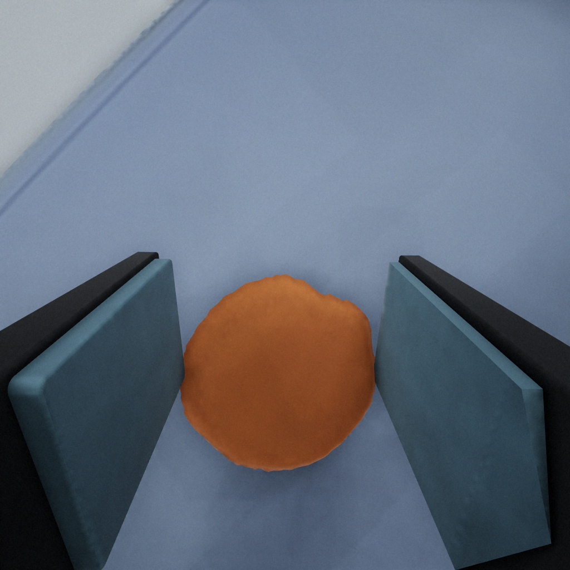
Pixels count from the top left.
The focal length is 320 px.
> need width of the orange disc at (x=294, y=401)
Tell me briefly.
About 4.2 cm across.
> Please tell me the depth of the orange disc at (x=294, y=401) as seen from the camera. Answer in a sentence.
Its depth is about 7.0 cm.
